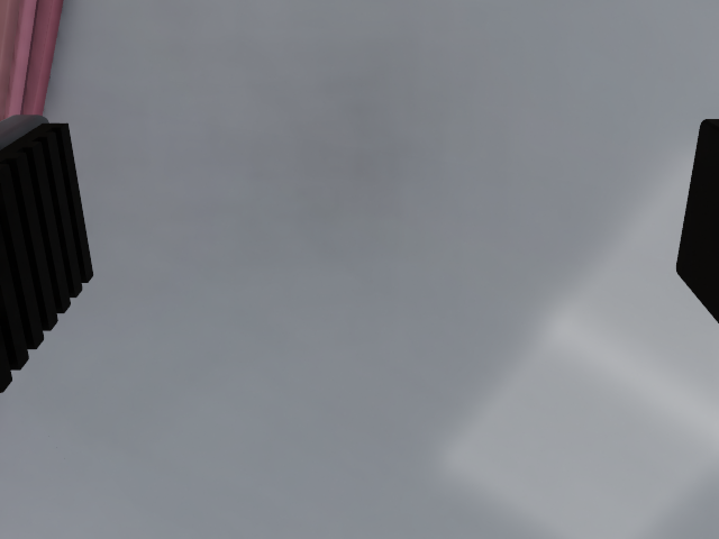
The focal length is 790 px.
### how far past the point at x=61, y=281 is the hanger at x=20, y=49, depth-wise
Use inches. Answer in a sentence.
From the camera, the hanger at x=20, y=49 is more distant than the point at x=61, y=281 by 3.9 in.

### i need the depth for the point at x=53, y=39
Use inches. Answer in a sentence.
Seen from the camera, the point at x=53, y=39 lies at a depth of 7.9 in.

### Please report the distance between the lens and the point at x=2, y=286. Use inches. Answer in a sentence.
From the lens, the point at x=2, y=286 is about 3.1 in away.

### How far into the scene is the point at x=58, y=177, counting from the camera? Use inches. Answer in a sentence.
From the viewpoint of this photo, the point at x=58, y=177 is 3.6 in away.

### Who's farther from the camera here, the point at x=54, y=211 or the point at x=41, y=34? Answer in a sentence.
Looking at the point at x=54, y=211 and the point at x=41, y=34, the one further back is the point at x=41, y=34.

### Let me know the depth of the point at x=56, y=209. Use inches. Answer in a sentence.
The image puts the point at x=56, y=209 at a depth of 3.6 in.

